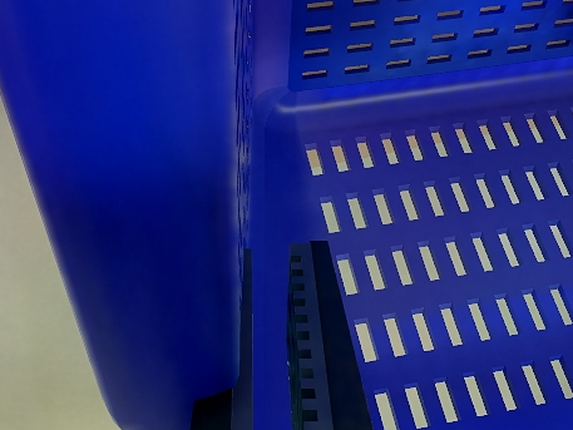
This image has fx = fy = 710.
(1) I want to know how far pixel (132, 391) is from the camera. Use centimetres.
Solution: Approximately 9.4 centimetres.
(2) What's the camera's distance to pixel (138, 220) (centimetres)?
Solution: Maybe 7.0 centimetres.
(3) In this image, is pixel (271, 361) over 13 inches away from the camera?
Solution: No.
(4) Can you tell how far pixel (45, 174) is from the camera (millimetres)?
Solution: It's 63 millimetres away.
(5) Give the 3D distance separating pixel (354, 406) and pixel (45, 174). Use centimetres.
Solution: Looks like 5.8 centimetres.
